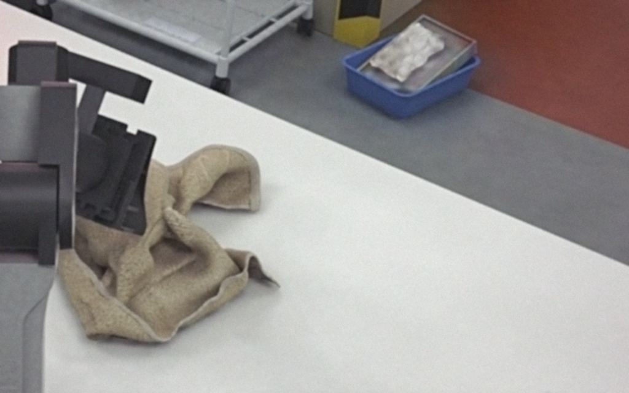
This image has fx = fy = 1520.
1. The point at column 150, row 328 — depth, in m?
approximately 1.53 m
2. The point at column 559, row 220 is how far from the blue bin seen at column 395, row 104, in m?
approximately 0.49 m
3. Need depth of the blue bin seen at column 395, row 104 from the camera. Measure in m.
approximately 3.46 m
